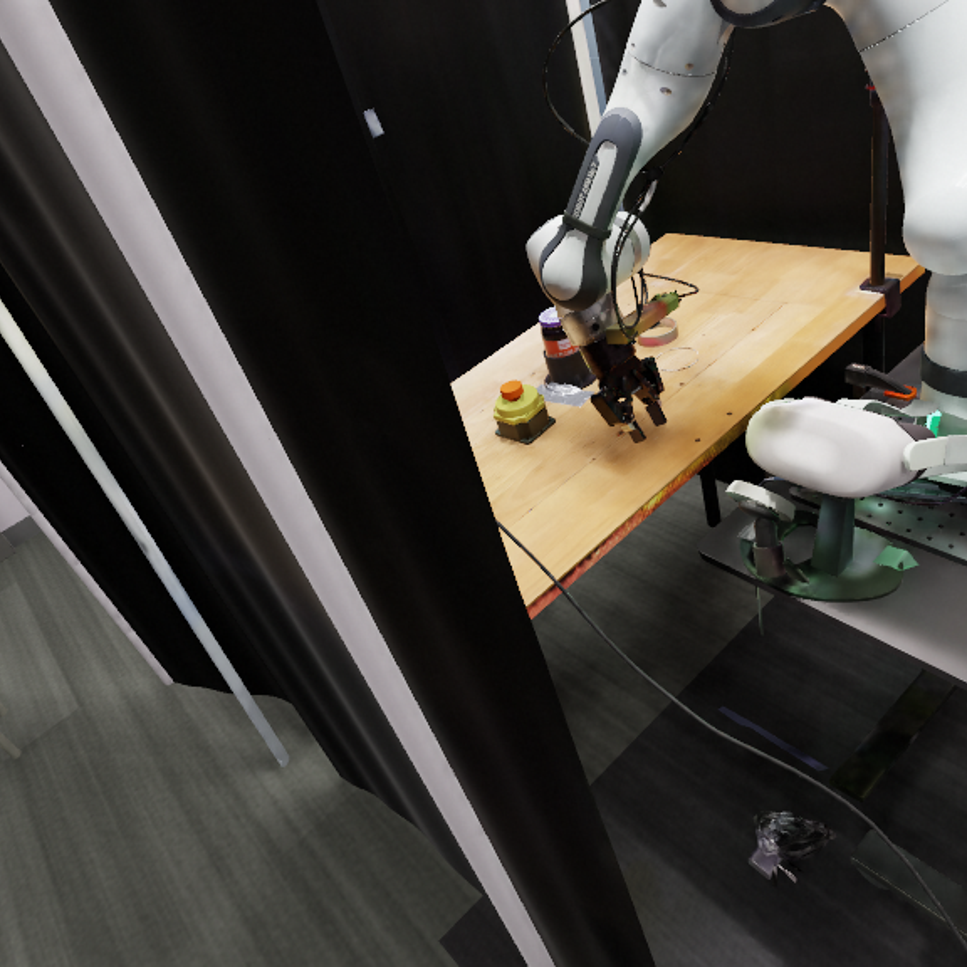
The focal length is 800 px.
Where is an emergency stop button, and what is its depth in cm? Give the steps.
Pixel: (521, 413)
Endpoints: (495, 403), (552, 424)
Size in pixels = √((552 - 495)² + (424 - 403)²) = 61 px
True size ≈ 10.9 cm
Depth = focal length × true size / size in pixels = 800 × 10.9 / 61 = 143.0 cm
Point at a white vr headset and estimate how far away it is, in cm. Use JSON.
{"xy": [830, 447], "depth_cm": 86.8}
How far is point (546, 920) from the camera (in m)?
1.237
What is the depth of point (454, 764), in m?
1.062
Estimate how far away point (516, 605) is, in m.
0.683
